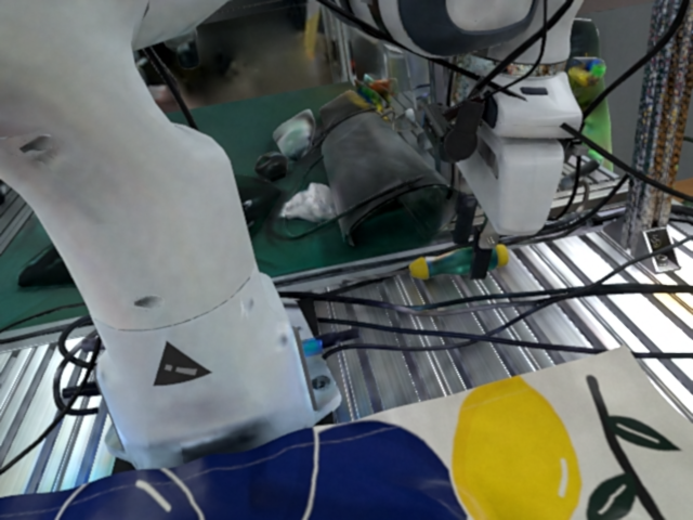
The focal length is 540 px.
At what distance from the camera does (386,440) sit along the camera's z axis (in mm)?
390

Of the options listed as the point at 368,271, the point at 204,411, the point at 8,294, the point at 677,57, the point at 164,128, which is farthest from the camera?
the point at 8,294

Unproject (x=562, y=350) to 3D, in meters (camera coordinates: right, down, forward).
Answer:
(0.184, 0.077, 0.462)

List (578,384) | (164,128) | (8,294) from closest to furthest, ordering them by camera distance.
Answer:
(164,128) < (578,384) < (8,294)

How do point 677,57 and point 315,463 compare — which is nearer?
point 315,463

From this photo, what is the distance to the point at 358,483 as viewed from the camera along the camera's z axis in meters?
0.368

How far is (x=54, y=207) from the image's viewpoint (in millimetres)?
269

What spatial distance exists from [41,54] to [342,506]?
310mm

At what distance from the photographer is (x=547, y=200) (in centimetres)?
42.7

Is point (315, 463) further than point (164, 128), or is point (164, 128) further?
point (315, 463)

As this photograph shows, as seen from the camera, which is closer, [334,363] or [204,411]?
[204,411]

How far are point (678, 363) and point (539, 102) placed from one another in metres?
0.242

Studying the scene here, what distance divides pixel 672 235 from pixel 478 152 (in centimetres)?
27.4

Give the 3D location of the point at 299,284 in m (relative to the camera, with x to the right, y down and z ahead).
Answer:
(-0.054, 0.028, 0.620)

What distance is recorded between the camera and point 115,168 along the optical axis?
10.11 inches

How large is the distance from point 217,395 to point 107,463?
0.518ft

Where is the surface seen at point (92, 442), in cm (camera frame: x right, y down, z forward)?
(-21.9, 15.7, 46.9)

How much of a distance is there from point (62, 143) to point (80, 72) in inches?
1.32

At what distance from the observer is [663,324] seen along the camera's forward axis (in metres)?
0.485

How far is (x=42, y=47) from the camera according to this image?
0.208m

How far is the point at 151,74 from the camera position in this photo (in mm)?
1758

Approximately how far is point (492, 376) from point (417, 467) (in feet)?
0.384

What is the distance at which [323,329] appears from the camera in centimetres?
54.3
